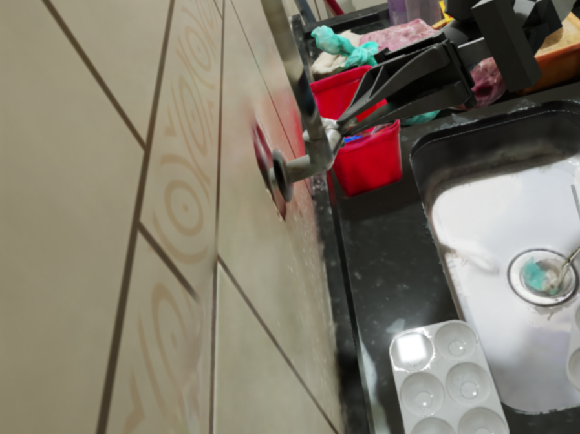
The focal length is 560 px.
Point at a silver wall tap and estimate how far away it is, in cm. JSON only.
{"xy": [318, 139], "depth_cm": 51.4}
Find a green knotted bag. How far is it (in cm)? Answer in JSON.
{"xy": [330, 39], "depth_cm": 88.0}
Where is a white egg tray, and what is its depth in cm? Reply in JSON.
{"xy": [443, 414], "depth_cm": 58.8}
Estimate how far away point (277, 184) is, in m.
0.525
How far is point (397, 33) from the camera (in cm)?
98.5
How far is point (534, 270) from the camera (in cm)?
86.3
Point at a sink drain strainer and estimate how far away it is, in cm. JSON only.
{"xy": [527, 270], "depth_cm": 86.3}
